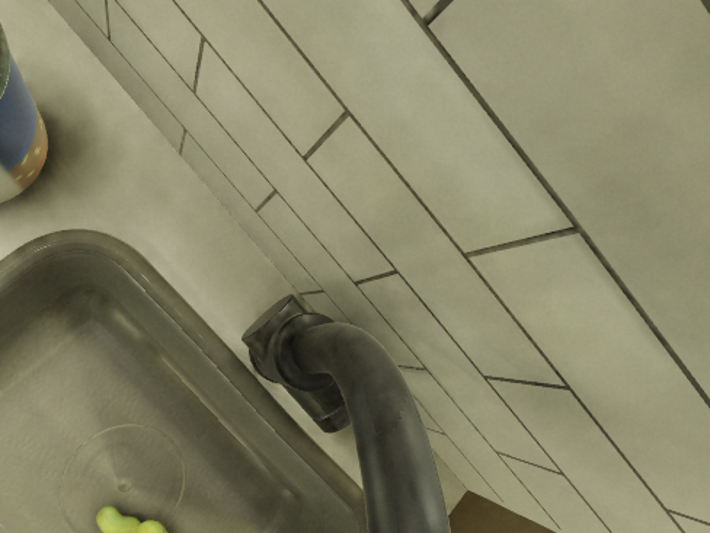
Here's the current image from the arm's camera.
pixel x=445, y=481 → pixel x=125, y=166 length (cm): 24.9
more remote of pixel x=170, y=520 and pixel x=392, y=462: pixel x=170, y=520
closer: pixel x=125, y=166 or pixel x=12, y=66: pixel x=12, y=66
pixel x=287, y=514 range from camera (cm): 30.5
pixel x=99, y=458 z distance from camera (cm): 26.8
pixel x=445, y=481 distance from lens (cm): 29.2
